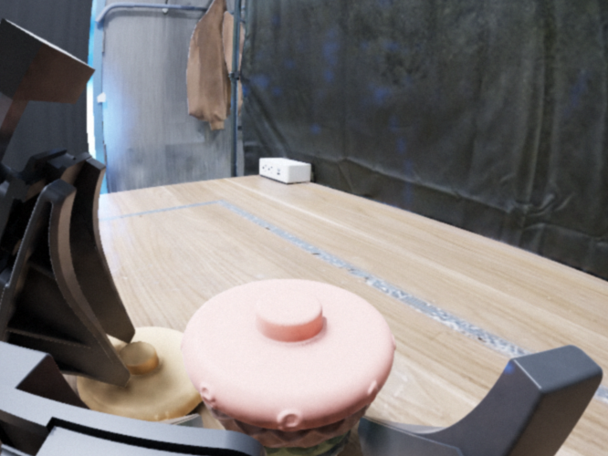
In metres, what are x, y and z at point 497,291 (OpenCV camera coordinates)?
(0.214, 0.070, 0.331)

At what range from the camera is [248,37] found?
2.801 feet

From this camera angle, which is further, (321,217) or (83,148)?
(83,148)

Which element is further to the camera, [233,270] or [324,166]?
[324,166]

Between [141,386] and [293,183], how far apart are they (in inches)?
26.76

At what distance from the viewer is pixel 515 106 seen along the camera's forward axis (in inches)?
16.06

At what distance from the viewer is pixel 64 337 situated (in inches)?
5.42

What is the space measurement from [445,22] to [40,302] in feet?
2.02

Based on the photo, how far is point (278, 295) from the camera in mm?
132

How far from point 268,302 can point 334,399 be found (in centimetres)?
4.6

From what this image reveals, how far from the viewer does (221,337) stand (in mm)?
118

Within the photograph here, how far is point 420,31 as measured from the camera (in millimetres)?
498

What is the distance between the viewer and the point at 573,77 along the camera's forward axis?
1.057 feet

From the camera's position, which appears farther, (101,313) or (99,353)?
(101,313)

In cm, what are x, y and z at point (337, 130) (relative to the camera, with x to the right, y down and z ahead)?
(7.4, -21.3, 72.3)

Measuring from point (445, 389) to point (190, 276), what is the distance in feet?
0.89

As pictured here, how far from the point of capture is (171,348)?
0.21 m

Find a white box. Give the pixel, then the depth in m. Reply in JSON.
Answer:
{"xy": [301, 175], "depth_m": 0.822}
